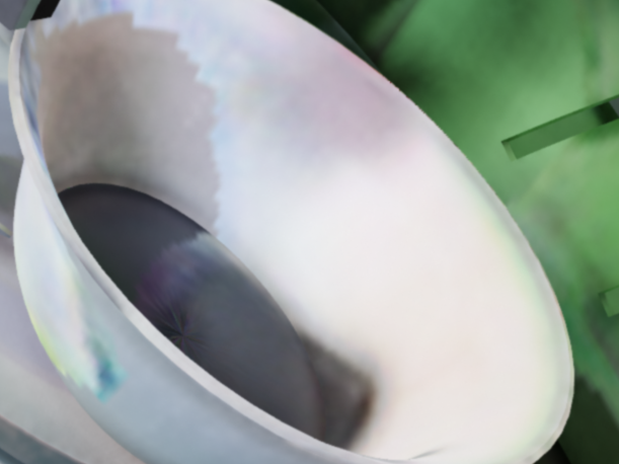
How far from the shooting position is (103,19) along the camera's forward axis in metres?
0.769

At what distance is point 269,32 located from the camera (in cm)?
80.2

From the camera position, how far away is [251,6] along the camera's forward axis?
2.628 ft

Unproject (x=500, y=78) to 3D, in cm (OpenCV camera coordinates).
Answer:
(4.8, -3.8, 88.5)

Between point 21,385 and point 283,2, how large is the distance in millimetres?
183

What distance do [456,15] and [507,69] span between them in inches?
0.83

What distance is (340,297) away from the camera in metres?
0.801

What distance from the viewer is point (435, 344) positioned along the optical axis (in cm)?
78.4

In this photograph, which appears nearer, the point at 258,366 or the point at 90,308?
the point at 90,308

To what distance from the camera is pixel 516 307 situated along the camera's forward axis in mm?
783

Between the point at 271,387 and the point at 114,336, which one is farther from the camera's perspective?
the point at 271,387

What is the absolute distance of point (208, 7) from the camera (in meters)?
0.794

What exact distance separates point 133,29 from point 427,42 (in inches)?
5.54

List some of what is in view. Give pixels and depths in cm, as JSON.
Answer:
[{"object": "white bowl", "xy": [261, 364], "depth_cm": 77.9}]

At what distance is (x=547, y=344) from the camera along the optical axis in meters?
0.774

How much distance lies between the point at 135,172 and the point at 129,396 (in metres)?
0.096

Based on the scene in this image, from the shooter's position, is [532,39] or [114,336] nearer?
[114,336]

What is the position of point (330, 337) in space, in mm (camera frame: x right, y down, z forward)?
(5, 24, 797)
